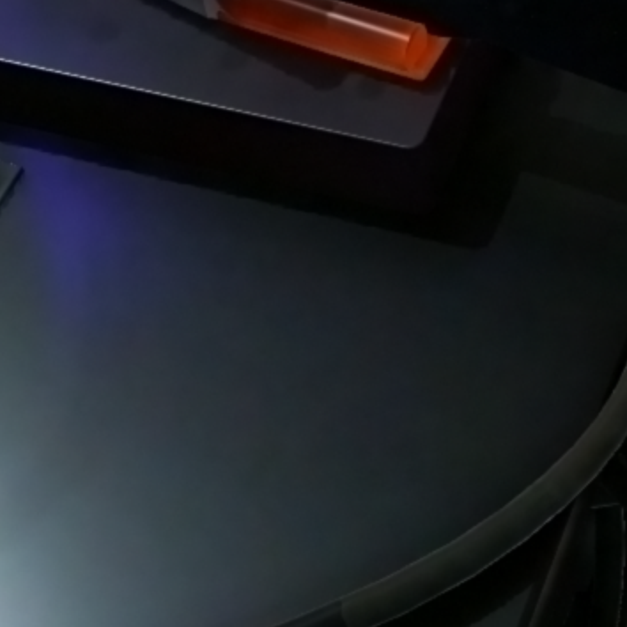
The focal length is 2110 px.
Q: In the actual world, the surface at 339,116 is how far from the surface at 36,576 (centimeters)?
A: 9 cm.
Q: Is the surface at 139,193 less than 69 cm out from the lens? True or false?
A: True.
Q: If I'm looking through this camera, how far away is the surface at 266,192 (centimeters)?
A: 37 cm.
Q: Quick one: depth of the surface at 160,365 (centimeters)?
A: 35 cm.
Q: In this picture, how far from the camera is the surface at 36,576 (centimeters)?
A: 33 cm.
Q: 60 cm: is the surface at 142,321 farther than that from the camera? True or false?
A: False.
